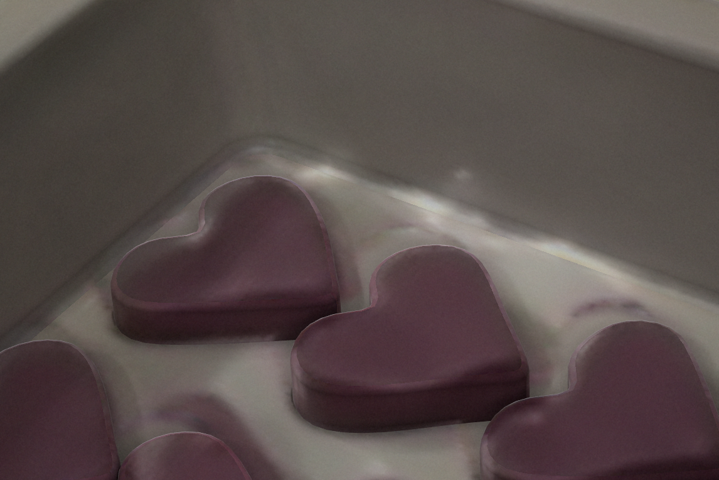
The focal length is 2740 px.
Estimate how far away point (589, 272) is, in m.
0.52
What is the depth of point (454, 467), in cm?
47.3
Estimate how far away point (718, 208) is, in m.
0.50
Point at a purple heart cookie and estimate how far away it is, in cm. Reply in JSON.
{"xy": [419, 343], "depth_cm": 48.6}
